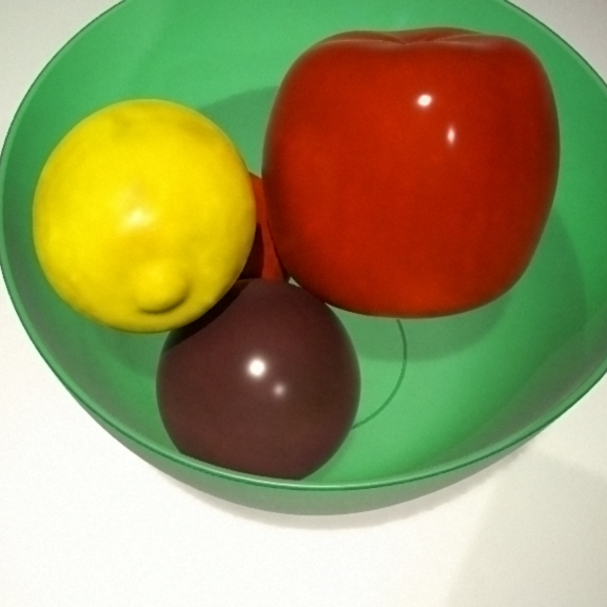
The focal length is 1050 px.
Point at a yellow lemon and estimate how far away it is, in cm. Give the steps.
Location: (116, 239)
Edges: (92, 320), (196, 111)
Size in pixels = sqrt((196 - 92)^2 + (320 - 111)^2) = 233 px
Real size: about 5.4 cm
Distance from the camera = focal length * real size / size in pixels = 1050 * 5.4 / 233 = 24.3 cm
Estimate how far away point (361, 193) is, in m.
0.240
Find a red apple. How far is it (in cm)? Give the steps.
Location: (379, 177)
Edges: (261, 172), (558, 172)
Size in pixels = 558 - 261 = 297 px
Real size: about 7.1 cm
Distance from the camera = focal length * real size / size in pixels = 1050 * 7.1 / 297 = 25.1 cm
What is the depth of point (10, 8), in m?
0.389
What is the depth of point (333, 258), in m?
0.252
